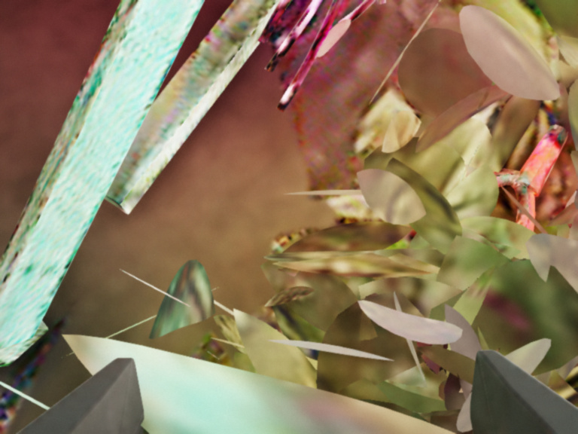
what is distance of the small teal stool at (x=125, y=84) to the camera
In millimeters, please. 238 mm
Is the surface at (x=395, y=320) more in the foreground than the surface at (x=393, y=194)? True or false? True
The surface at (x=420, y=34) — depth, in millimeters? 314 mm
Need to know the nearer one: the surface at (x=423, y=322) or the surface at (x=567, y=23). The surface at (x=423, y=322)
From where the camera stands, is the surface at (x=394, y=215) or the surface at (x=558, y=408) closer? The surface at (x=558, y=408)
